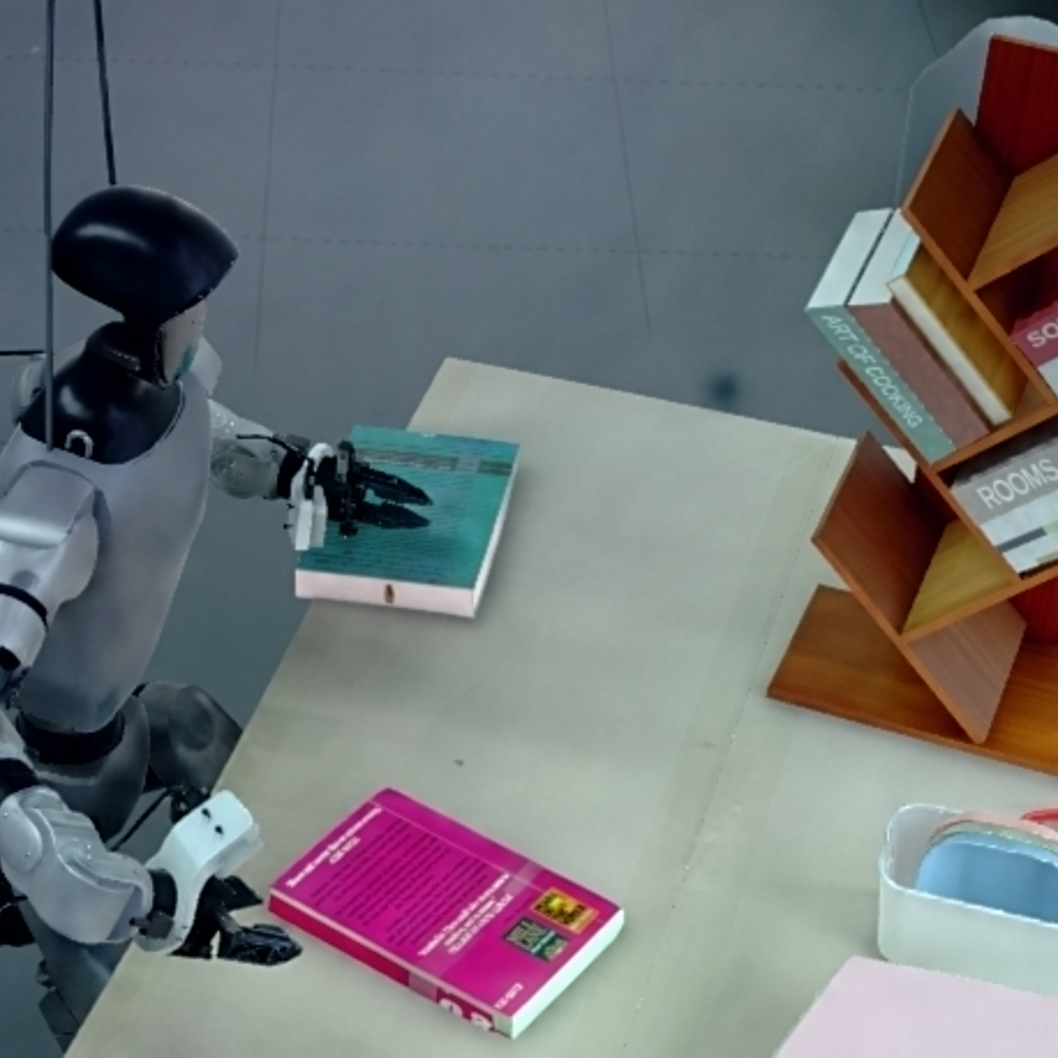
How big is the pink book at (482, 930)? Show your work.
Actual size ~ 24.1 cm
Endpoints: (318, 842), (573, 979)
Size in pixels = sqrt((573 - 318)**2 + (979 - 842)**2) = 289 px
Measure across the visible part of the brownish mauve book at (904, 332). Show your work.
Actual size ~ 16.5 cm
Endpoints: (872, 254), (950, 441)
Size in pixels = sqrt((950 - 872)**2 + (441 - 254)**2) = 203 px
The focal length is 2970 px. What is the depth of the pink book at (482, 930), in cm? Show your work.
Depth = focal length * actual size / size in pixels = 2970 * 24.1 / 289 = 247.7 cm
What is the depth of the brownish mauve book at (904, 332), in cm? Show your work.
Depth = focal length * actual size / size in pixels = 2970 * 16.5 / 203 = 241.4 cm
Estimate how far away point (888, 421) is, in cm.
241.6
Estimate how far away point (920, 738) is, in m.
2.592
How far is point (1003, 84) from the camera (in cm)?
239.8
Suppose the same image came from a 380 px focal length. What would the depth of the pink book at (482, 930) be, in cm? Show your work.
Depth = focal length * actual size / size in pixels = 380 * 24.1 / 289 = 31.7 cm
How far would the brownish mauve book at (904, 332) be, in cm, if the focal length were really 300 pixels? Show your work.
Depth = focal length * actual size / size in pixels = 300 * 16.5 / 203 = 24.4 cm
